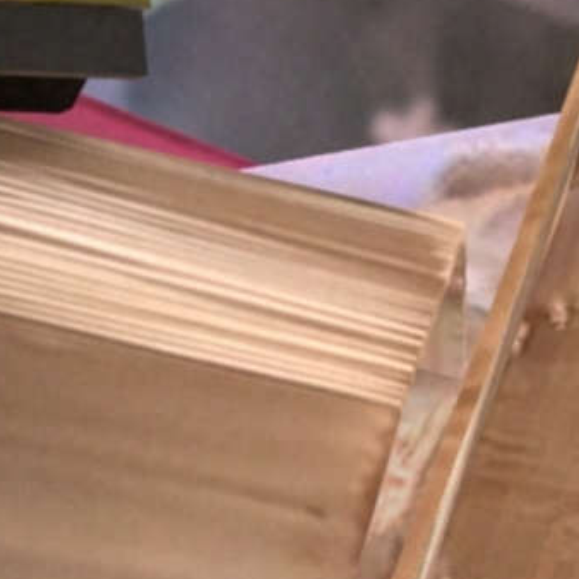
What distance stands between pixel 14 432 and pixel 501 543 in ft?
0.244

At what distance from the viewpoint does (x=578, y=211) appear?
58.3cm

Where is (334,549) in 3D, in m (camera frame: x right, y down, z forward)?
(0.005, 0.028, 0.515)

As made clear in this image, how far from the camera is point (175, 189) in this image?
0.534 m

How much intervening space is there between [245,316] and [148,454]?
19mm

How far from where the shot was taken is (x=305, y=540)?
51.5 cm

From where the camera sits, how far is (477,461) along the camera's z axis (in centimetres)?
57.1

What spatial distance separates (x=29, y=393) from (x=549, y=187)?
0.200ft

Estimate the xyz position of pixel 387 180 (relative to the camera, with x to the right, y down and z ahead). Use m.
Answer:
(0.012, -0.013, 0.583)

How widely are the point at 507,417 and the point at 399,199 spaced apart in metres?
0.031

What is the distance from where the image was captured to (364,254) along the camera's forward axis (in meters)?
0.528

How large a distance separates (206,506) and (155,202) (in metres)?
0.037

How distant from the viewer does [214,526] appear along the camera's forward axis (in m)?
0.517

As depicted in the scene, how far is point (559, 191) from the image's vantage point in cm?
54.6

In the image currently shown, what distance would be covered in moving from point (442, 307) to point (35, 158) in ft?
0.171

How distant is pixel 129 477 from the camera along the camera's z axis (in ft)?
1.699

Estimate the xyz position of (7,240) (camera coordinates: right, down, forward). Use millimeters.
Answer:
(-31, -5, 526)

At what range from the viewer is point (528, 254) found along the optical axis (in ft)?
1.701
